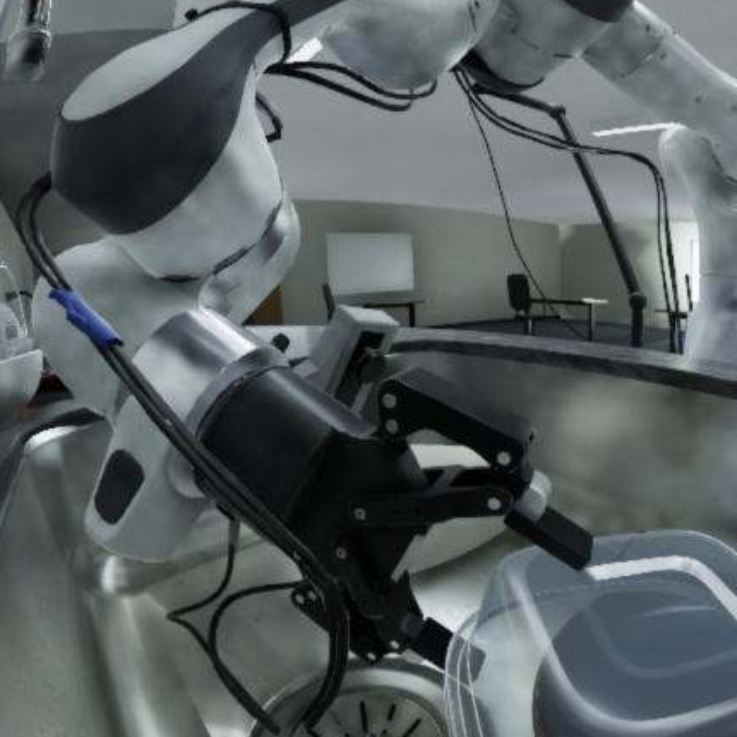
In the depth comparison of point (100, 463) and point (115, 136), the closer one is point (115, 136).
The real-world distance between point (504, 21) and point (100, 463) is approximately 515 mm.
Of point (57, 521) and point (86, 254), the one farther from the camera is point (57, 521).
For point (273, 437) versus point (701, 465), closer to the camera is point (273, 437).
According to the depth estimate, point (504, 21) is 357 mm from the camera.
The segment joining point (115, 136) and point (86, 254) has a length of 122 mm.
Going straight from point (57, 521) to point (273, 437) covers 241 mm.
